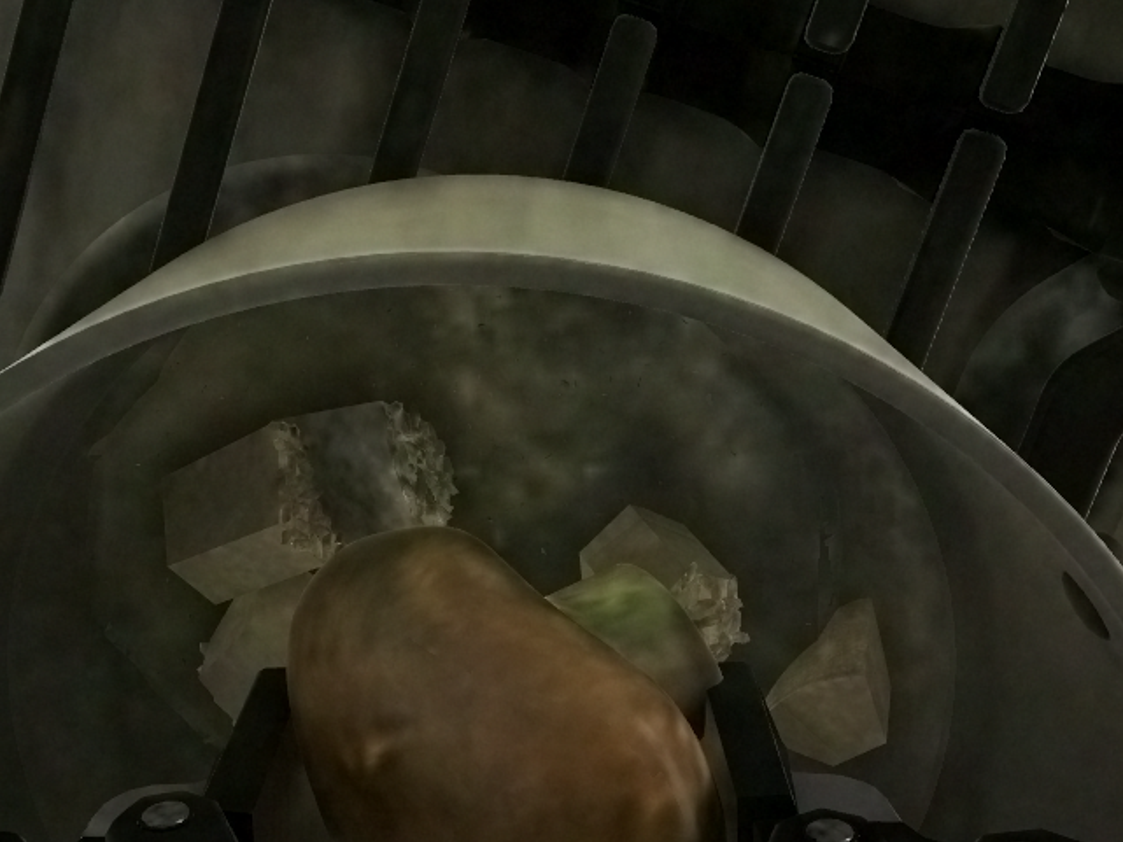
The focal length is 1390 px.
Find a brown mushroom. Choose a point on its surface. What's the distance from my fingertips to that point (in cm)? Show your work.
Where the fingertips would meet: pixel (504, 728), depth ≈ 19.3 cm
Brown mushroom: pixel (600, 814), depth ≈ 14.8 cm
Forward = object depth - fingertip depth = 14.8 - 19.3 = -4.5 cm
Right of the fingertips ≈ 1.1 cm
Down from the fingertips ≈ -0.5 cm
Total distance = sqrt(forward^2 + right^2 + down^2) = sqrt((-4.5)^2 + 1.1^2 + (-0.5)^2) = 4.7 cm
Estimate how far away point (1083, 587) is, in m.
0.18
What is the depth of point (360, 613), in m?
0.16
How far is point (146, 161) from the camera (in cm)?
32.7
